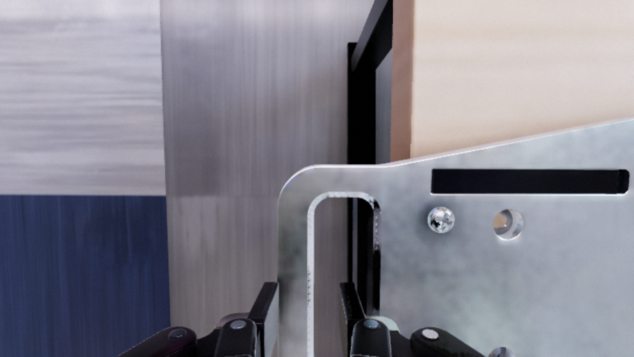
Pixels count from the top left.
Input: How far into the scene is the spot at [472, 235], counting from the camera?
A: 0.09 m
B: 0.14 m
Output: B
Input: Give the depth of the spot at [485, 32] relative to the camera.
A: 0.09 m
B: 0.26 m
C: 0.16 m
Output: C
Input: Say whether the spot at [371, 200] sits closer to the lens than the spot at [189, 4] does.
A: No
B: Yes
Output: B
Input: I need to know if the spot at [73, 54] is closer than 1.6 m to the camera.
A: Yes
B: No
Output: A
